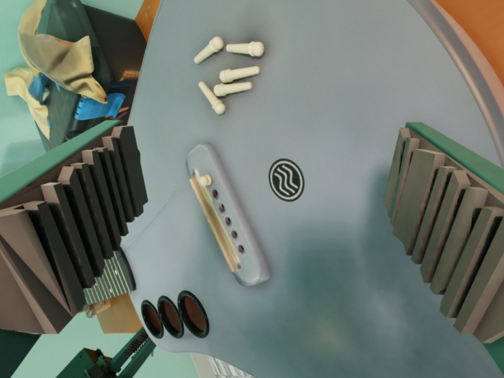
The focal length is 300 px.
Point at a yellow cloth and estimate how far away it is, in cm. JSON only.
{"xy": [15, 86], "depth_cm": 41.9}
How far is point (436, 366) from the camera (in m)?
0.14
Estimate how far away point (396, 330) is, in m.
0.15
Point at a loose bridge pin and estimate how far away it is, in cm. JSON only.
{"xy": [233, 75], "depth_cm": 17.9}
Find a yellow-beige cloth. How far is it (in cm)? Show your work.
Position in the image: (63, 65)
Edge pixels: (22, 15), (107, 102)
Span in the image = √((107 - 22)² + (102 - 15)²) = 122 px
True span ≈ 13.4 cm
Distance from the camera = focal length · true span / span in the image = 300 · 13.4 / 122 = 33.0 cm
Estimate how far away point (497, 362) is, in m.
0.05
